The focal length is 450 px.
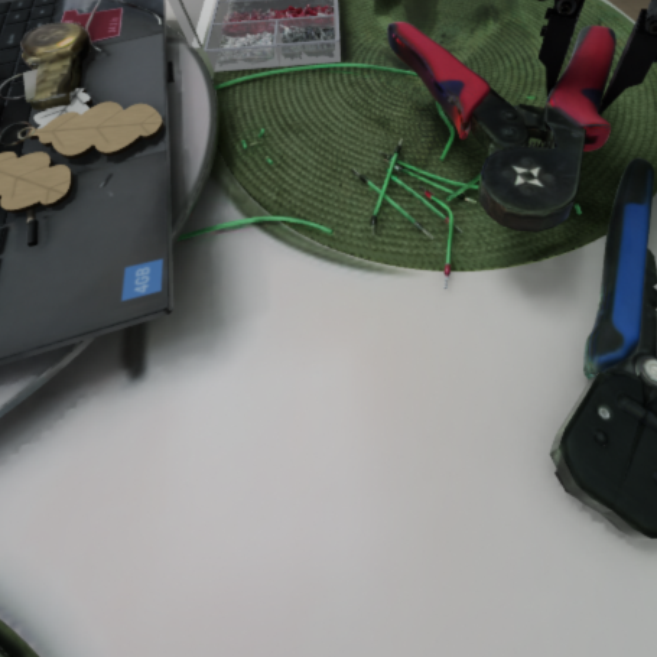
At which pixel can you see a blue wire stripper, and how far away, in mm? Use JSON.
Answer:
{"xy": [638, 416], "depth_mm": 195}

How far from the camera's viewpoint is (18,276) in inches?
9.61

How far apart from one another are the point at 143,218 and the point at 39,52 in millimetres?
166

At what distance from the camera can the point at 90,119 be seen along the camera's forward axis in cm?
26.7

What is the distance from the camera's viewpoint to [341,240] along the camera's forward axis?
0.28 metres

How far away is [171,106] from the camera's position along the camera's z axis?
301 mm

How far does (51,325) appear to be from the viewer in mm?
231

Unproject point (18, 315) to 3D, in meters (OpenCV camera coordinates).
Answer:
(-0.138, -0.017, 0.236)

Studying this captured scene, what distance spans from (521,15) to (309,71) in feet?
0.68

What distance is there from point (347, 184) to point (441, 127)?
8.5 centimetres

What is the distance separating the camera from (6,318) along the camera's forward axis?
0.24 metres

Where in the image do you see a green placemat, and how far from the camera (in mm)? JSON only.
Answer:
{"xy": [367, 120], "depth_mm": 306}

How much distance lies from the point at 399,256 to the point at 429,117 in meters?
0.12

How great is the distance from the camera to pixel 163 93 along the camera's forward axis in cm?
27.8

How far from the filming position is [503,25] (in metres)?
0.32

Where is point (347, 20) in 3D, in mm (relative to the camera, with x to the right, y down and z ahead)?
(19, -291, 351)
